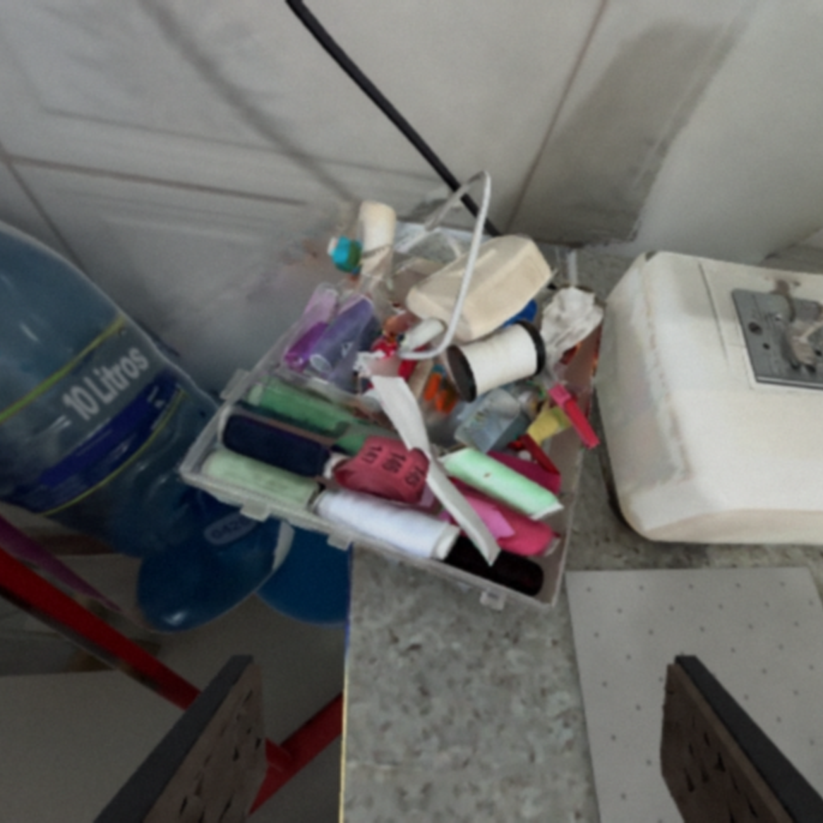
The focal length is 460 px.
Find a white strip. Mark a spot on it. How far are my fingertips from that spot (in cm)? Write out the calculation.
Where the fingertips would meet: pixel (463, 717), depth ≈ 9.2 cm
White strip: pixel (391, 403), depth ≈ 20.5 cm
Forward = object depth - fingertip depth = 20.5 - 9.2 = 11.3 cm
Right of the fingertips ≈ -3.0 cm
Down from the fingertips ≈ -6.5 cm
Total distance = sqrt(forward^2 + right^2 + down^2) = sqrt(11.3^2 + (-3.0)^2 + (-6.5)^2) = 13.4 cm
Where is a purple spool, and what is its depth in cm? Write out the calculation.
Location: (348, 331)
Edge pixels: (317, 368), (366, 297)
Apparent size = sqrt((366 - 317)^2 + (368 - 297)^2) = 86 px
Actual size ≈ 4.4 cm
Depth = focal length * actual size / apparent size = 460 * 4.4 / 86 = 23.5 cm
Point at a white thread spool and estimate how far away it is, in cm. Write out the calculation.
Location: (362, 511)
Edge pixels: (316, 499), (454, 544)
Apparent size = sqrt((454 - 316)^2 + (544 - 499)^2) = 145 px
Actual size ≈ 6.3 cm
Depth = focal length * actual size / apparent size = 460 * 6.3 / 145 = 20.0 cm
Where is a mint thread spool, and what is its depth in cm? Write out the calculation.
Location: (468, 458)
Edge pixels: (445, 450), (554, 514)
Apparent size = sqrt((554 - 445)^2 + (514 - 450)^2) = 126 px
Actual size ≈ 5.6 cm
Depth = focal length * actual size / apparent size = 460 * 5.6 / 126 = 20.4 cm
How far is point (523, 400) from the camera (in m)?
0.25
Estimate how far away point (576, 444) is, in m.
0.24
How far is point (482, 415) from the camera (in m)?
0.22
